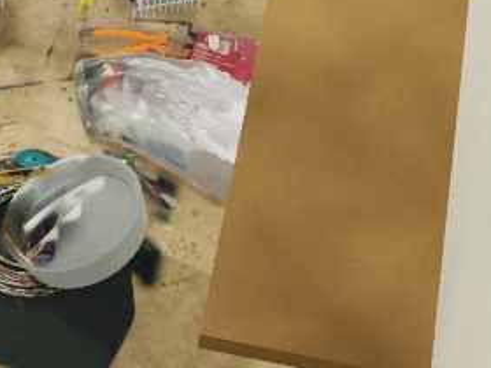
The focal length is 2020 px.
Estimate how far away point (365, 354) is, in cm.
173.7
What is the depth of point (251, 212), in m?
1.838
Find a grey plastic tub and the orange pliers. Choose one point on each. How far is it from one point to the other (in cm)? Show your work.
Grey plastic tub: pixel (67, 246), depth ~ 246.7 cm
Orange pliers: pixel (148, 46), depth ~ 280.3 cm
Gap in the image plane ~ 26.5 cm
Depth gap = 280.3 - 246.7 = 33.6 cm
Total distance = sqrt(gap in the image plane**2 + depth gap**2) = sqrt(26.5**2 + 33.6**2) = 42.8 cm
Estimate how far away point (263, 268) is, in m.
1.795
